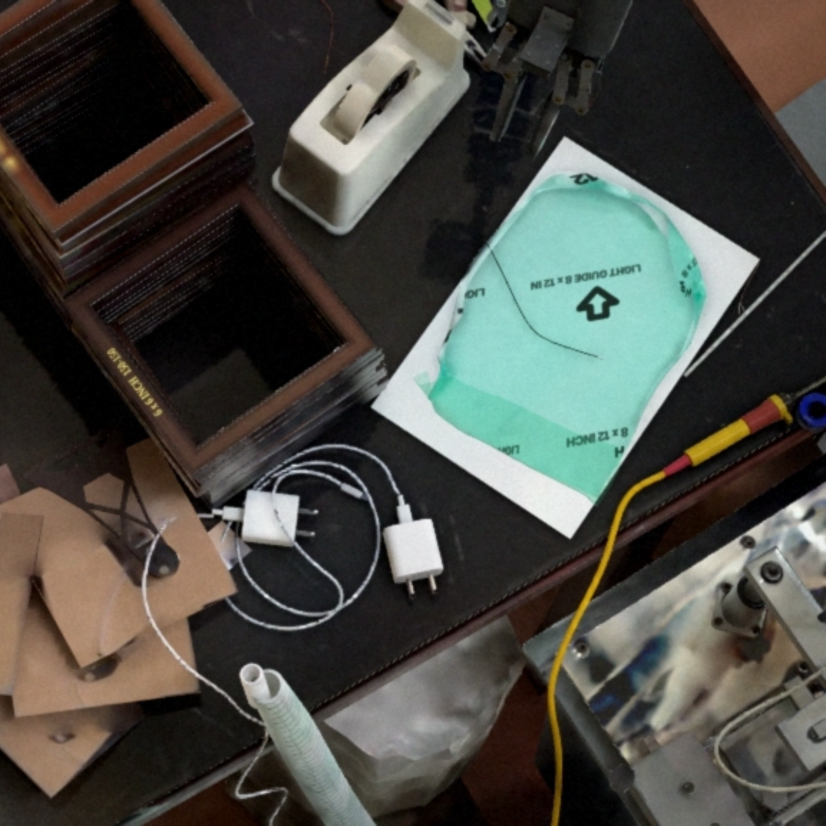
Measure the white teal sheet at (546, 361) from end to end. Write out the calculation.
Physical size ≈ 30.3 cm
Edge pixels: (471, 475), (657, 195)
Size in the image = √((657 - 471)² + (475 - 195)²) = 336 px
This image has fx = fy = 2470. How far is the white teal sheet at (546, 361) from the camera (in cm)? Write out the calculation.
Depth = focal length · physical size / size in the image = 2470 · 30.3 / 336 = 222.7 cm
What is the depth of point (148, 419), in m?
1.94
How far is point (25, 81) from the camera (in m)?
2.00
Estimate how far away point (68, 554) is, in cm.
202.3
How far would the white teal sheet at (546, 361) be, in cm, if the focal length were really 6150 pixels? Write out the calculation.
Depth = focal length · physical size / size in the image = 6150 · 30.3 / 336 = 554.6 cm
